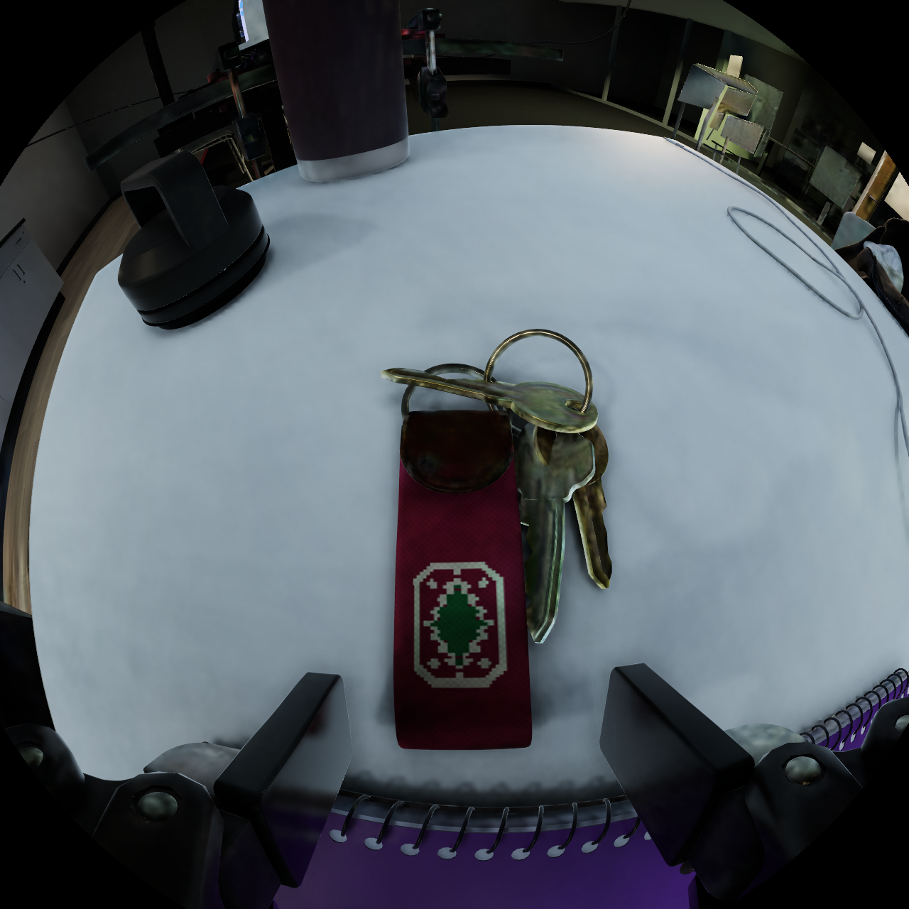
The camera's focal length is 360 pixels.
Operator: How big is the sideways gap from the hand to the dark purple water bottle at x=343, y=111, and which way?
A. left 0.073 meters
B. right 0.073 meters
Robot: A
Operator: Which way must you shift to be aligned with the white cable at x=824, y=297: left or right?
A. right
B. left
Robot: A
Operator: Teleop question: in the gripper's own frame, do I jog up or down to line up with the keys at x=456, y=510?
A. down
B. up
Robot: B
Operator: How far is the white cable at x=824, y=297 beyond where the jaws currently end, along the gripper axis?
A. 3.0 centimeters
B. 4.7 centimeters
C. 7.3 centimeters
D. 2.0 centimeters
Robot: C
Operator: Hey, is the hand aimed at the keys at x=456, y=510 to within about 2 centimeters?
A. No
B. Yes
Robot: A
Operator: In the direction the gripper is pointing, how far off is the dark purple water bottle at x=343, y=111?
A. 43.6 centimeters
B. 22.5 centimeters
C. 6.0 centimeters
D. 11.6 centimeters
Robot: C
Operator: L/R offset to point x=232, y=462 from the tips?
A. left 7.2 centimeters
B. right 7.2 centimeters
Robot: A
